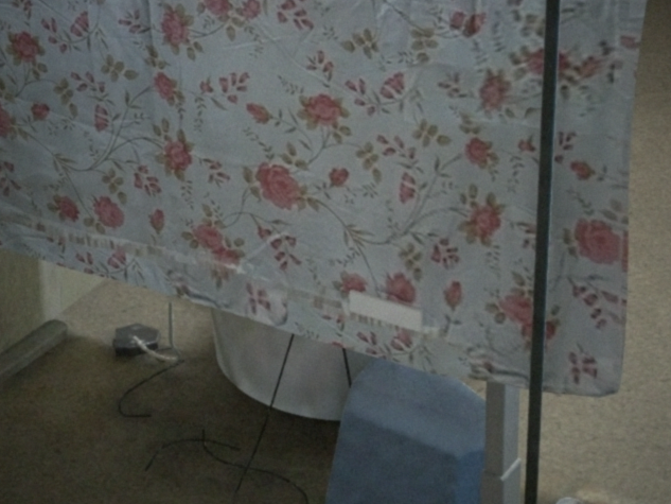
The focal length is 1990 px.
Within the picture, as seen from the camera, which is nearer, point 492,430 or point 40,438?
point 492,430

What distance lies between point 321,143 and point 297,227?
0.171 metres

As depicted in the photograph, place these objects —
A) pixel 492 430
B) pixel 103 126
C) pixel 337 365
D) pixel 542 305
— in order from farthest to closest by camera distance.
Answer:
pixel 337 365 → pixel 492 430 → pixel 103 126 → pixel 542 305

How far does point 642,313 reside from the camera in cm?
489.7

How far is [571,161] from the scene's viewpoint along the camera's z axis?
3076mm

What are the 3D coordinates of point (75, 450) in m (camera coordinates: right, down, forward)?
(-0.583, 0.445, 4.467)

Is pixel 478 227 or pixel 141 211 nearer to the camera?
pixel 478 227

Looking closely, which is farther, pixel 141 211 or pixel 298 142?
pixel 141 211

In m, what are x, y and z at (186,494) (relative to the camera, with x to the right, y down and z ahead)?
(-0.325, 0.527, 4.320)

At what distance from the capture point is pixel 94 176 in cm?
350.9

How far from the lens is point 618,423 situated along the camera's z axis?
4.507 metres

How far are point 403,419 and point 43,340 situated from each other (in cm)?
113.0

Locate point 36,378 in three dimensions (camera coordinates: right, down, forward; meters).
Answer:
(-0.709, 0.299, 4.715)

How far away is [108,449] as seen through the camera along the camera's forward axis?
4.468 meters

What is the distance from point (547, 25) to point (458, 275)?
517mm

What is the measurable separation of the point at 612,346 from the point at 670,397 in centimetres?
142.7

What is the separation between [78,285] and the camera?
4.997 metres

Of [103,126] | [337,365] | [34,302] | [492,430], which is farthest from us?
[34,302]

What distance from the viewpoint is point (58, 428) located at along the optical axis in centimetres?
454.1

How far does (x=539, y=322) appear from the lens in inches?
123.48

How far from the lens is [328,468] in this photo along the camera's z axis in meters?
4.390

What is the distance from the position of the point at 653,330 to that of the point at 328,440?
89.6cm

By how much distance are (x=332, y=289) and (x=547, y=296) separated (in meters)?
0.377
